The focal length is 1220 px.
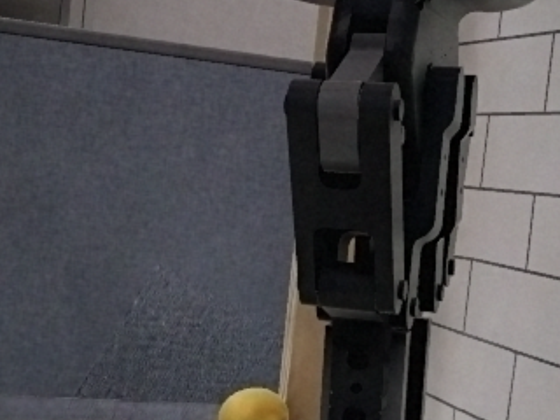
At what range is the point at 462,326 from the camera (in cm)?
62.3

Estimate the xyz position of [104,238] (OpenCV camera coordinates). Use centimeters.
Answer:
(-11.5, 1.9, 79.9)

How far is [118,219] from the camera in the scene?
0.802 meters

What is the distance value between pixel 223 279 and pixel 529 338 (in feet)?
0.999

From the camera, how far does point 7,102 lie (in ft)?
2.549

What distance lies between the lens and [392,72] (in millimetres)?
297

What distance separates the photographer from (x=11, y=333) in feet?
2.547

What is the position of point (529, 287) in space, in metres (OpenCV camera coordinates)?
(0.116, 0.036, 0.570)

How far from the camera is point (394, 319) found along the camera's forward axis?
314mm

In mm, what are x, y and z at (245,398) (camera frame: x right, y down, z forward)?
(-17, 93, 605)

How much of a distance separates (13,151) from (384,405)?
1.664ft

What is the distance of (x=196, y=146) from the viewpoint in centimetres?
82.2

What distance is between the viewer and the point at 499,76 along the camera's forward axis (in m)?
0.613

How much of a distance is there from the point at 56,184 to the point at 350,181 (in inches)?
20.64

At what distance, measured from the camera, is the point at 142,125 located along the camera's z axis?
809mm
